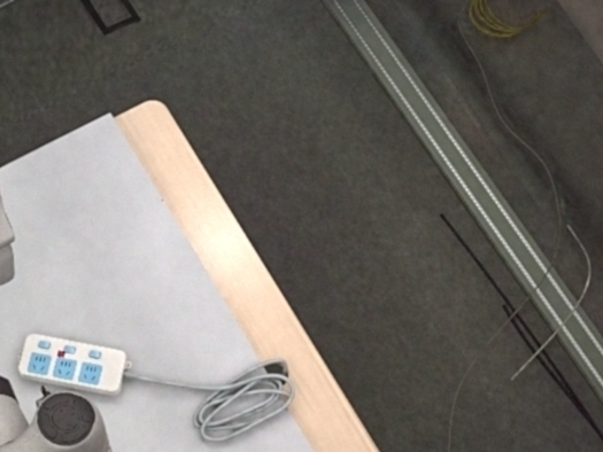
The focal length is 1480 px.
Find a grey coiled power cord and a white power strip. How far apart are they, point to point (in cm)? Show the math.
Grey coiled power cord: pixel (201, 410), depth ~ 239.5 cm
White power strip: pixel (106, 378), depth ~ 239.7 cm
Gap across the image ~ 16.3 cm
Depth gap = 239.7 - 239.5 = 0.2 cm
Straight-line distance = sqrt(gap across the image**2 + depth gap**2) = sqrt(16.3**2 + 0.2**2) = 16.3 cm
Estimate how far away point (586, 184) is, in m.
3.269
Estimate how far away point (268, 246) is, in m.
3.202
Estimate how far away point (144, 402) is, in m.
2.414
